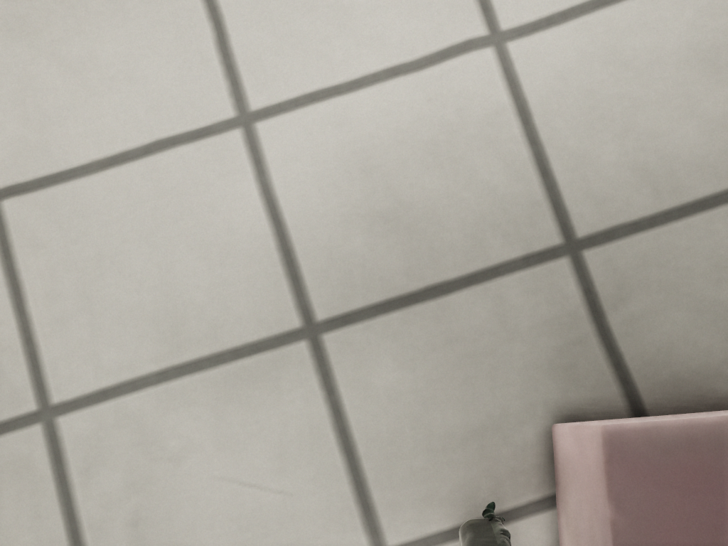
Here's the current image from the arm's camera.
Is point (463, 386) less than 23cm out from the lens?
yes

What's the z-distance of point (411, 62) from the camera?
Approximately 15.2cm.

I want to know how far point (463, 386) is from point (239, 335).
Just about 3.9cm.

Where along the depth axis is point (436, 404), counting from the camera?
I'd say 14.2cm.

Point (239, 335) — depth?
Somewhere near 14.6cm.

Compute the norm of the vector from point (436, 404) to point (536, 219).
Around 3.6cm.

